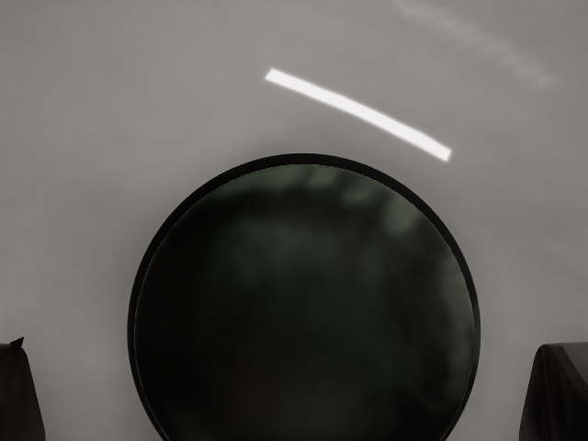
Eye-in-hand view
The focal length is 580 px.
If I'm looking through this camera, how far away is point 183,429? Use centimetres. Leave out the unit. 7.2
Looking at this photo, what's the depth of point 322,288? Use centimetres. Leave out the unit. 7.1
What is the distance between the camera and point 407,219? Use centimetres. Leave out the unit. 7.6
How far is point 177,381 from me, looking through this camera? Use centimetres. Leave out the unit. 7.2
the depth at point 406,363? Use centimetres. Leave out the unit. 7.1
